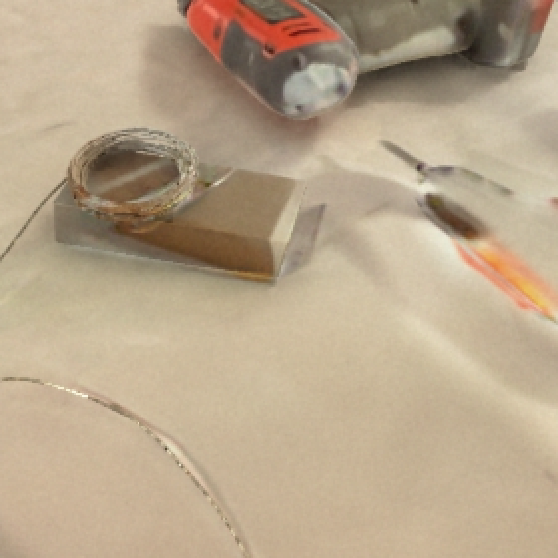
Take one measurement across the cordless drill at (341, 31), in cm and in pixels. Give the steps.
Real span ~ 19.1 cm
Opposite edges: (209, 50), (553, 2)
Span in the image = sqrt((553 - 209)**2 + (50 - 2)**2) = 347 px
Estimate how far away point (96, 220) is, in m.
0.274
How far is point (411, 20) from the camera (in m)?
0.359
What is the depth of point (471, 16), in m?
0.371
